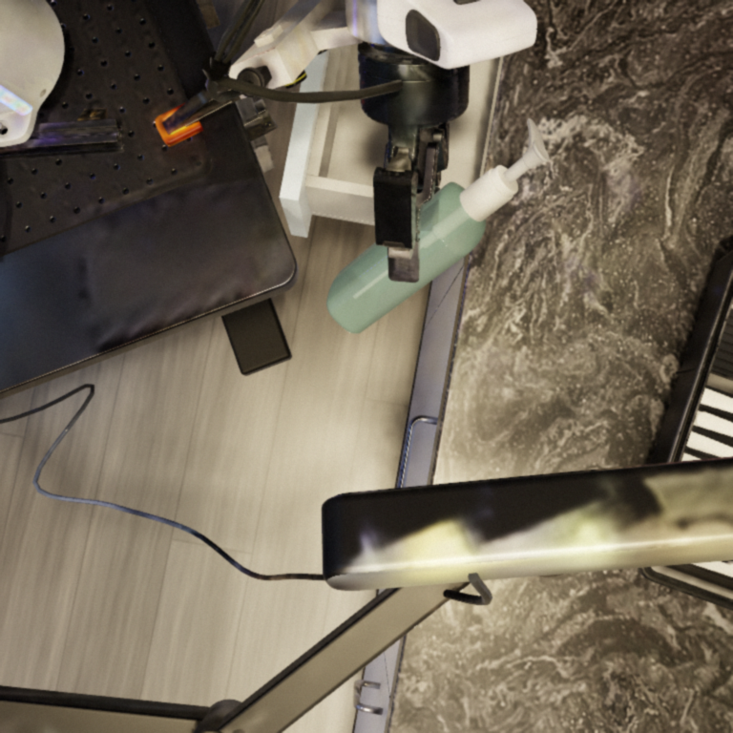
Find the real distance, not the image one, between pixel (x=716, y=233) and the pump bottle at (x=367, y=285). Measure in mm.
350
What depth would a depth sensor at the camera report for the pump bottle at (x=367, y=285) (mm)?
657
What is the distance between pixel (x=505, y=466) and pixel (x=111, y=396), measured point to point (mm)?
1022
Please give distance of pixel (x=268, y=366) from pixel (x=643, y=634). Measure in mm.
893
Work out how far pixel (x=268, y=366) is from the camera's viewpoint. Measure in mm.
1507
